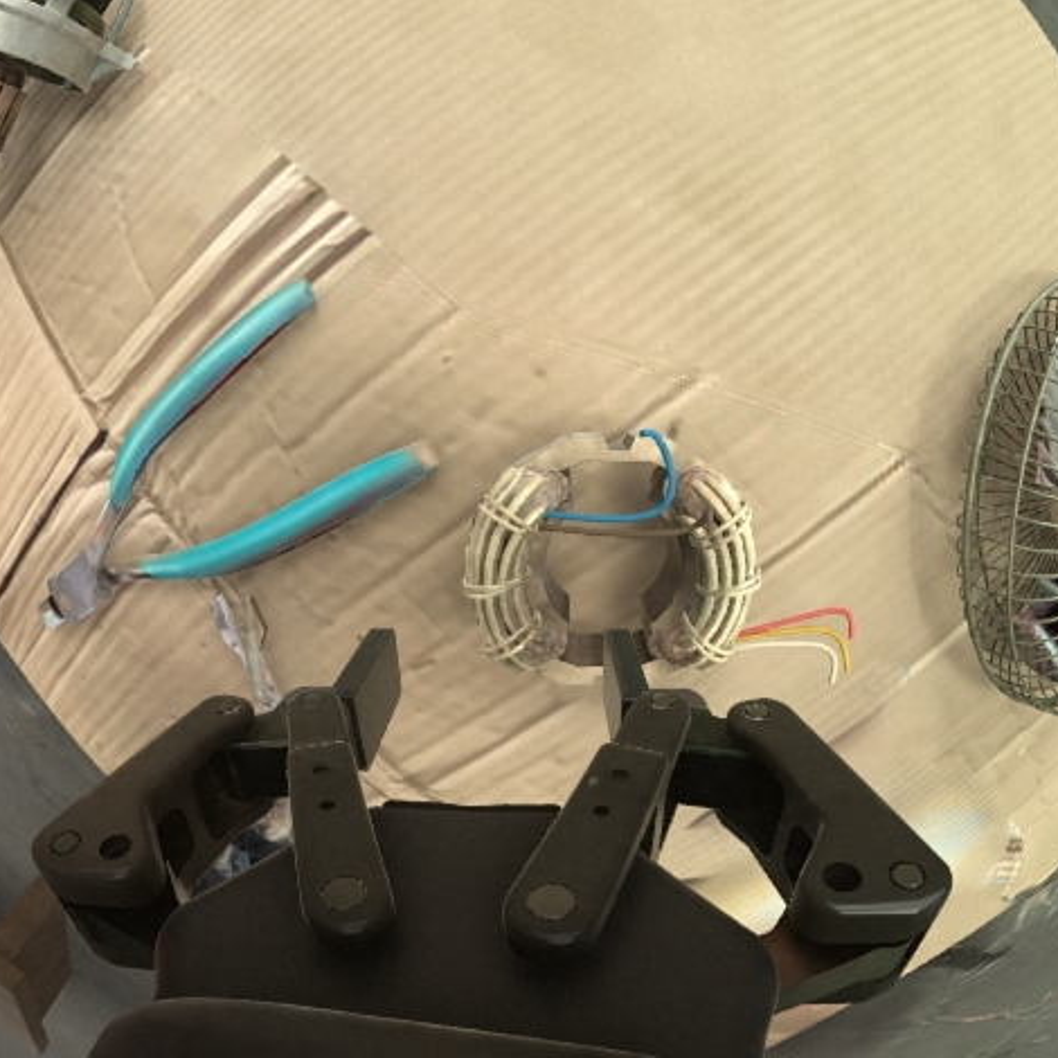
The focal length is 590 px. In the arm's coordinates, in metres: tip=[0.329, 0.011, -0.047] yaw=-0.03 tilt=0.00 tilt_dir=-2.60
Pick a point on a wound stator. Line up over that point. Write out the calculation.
Wound stator: at (505, 534)
Spot straight below the gripper: (504, 632)
Error right in the picture ≈ 0.001 m
Error up in the picture ≈ 0.031 m
Picture right, in the arm's axes = (cos(yaw), sin(yaw)) = (cos(-0.03), sin(-0.03)) = (1.000, -0.030)
Picture up, in the arm's axes = (-sin(yaw), cos(yaw)) = (0.030, 1.000)
Move = error right × picture right + error up × picture up = 0.001 × (1.000, -0.030) + 0.031 × (0.030, 1.000) = (0.002, 0.031) m
Goal = tip + move = (0.329, 0.011) + (0.002, 0.031) = (0.331, 0.042) m
Length of the move = √(0.002² + 0.031²) = 0.031 m
Lined up to begin with (within 0.02 m)? 0.031 ≥ 0.02, so no
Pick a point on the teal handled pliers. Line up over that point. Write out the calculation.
Teal handled pliers: at (84, 577)
Spot straight below the gripper: (504, 632)
Error right in the picture ≈ -0.218 m
Error up in the picture ≈ -0.005 m, ignoring height (the point only appears above the landing spot because of the viewpoint)
Picture right, in the arm's axes = (cos(yaw), sin(yaw)) = (cos(-0.03), sin(-0.03)) = (1.000, -0.030)
Picture up, in the arm's axes = (-sin(yaw), cos(yaw)) = (0.030, 1.000)
Move = error right × picture right + error up × picture up = -0.218 × (1.000, -0.030) + (-0.005) × (0.030, 1.000) = (-0.218, 0.002) m
Goal = tip + move = (0.329, 0.011) + (-0.218, 0.002) = (0.111, 0.013) m
Length of the move = √((-0.218)² + 0.002²) = 0.218 m
Lined up to begin with (within 0.02 m)? 0.218 ≥ 0.02, so no
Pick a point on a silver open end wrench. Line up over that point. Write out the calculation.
Silver open end wrench: at (264, 680)
Spot straight below the gripper: (504, 632)
Error right in the picture ≈ -0.119 m
Error up in the picture ≈ -0.056 m
Picture right, in the arm's axes = (cos(yaw), sin(yaw)) = (cos(-0.03), sin(-0.03)) = (1.000, -0.030)
Picture up, in the arm's axes = (-sin(yaw), cos(yaw)) = (0.030, 1.000)
Move = error right × picture right + error up × picture up = -0.119 × (1.000, -0.030) + (-0.056) × (0.030, 1.000) = (-0.121, -0.052) m
Goal = tip + move = (0.329, 0.011) + (-0.121, -0.052) = (0.208, -0.041) m
Length of the move = √((-0.121)² + (-0.052)²) = 0.132 m
Lined up to begin with (within 0.02 m)? 0.132 ≥ 0.02, so no
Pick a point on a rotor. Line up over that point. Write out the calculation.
Rotor: at (68, 34)
Spot straight below the gripper: (504, 632)
Error right in the picture ≈ -0.174 m
Error up in the picture ≈ 0.241 m
Picture right, in the arm's axes = (cos(yaw), sin(yaw)) = (cos(-0.03), sin(-0.03)) = (1.000, -0.030)
Picture up, in the arm's axes = (-sin(yaw), cos(yaw)) = (0.030, 1.000)
Move = error right × picture right + error up × picture up = -0.174 × (1.000, -0.030) + 0.241 × (0.030, 1.000) = (-0.167, 0.246) m
Goal = tip + move = (0.329, 0.011) + (-0.167, 0.246) = (0.162, 0.257) m
Length of the move = √((-0.167)² + 0.246²) = 0.297 m
Lined up to begin with (within 0.02 m)? 0.297 ≥ 0.02, so no
